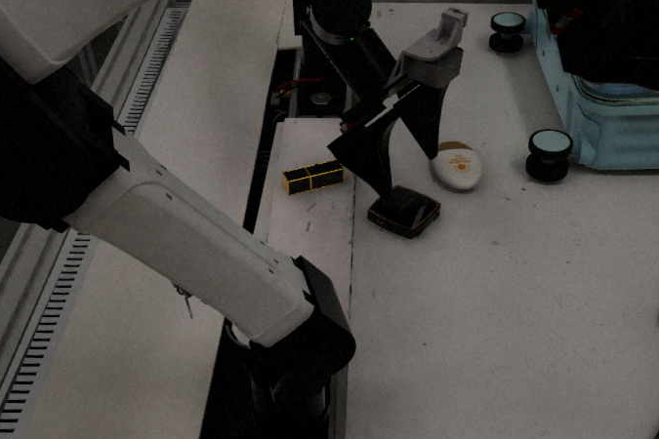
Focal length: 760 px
- How far is the black square compact at 404,214 away from the white oval bottle at 465,164?
- Looks like 4.8 in.
- Is the white oval bottle at 465,164 small enough across to fit a 3 in opening? True or false?
- true
- What distance is the white oval bottle at 465,164 from the camera at?
- It's 37.6 in away.
